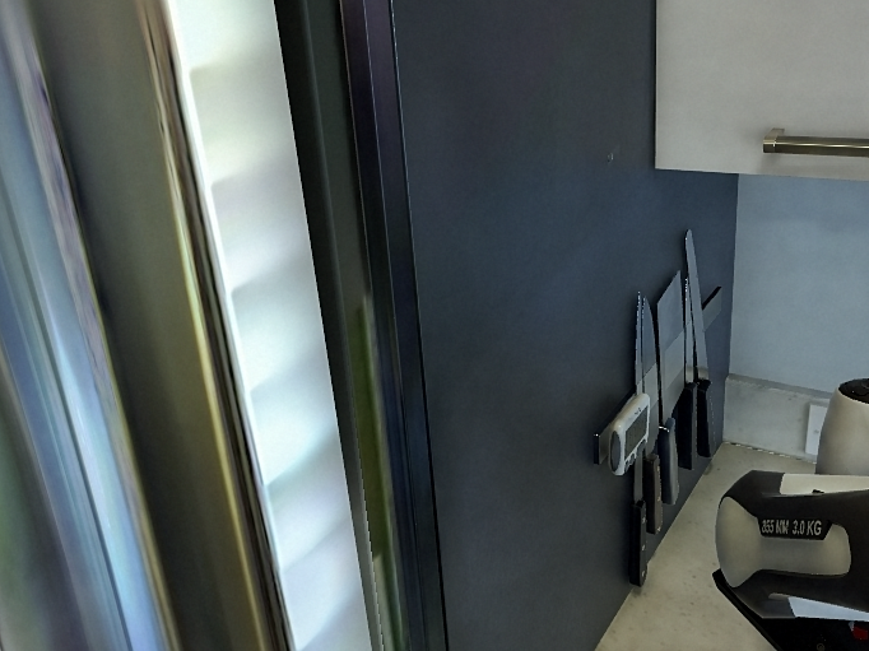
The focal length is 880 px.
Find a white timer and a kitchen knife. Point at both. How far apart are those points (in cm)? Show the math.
White timer: at (631, 443), depth ≈ 88.3 cm
Kitchen knife: at (639, 548), depth ≈ 99.7 cm
Difference in the image plane ≈ 14.5 cm
Depth difference = 99.7 − 88.3 = 11.4 cm
Distance = √(difference in the image plane² + depth difference²) = √(14.5² + 11.4²) = 18.4 cm
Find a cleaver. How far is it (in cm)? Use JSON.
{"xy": [673, 328], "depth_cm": 100.5}
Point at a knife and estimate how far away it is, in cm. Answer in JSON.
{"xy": [703, 424], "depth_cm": 115.3}
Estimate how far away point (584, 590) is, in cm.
91.4
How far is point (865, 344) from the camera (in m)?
1.156
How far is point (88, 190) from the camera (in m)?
0.493
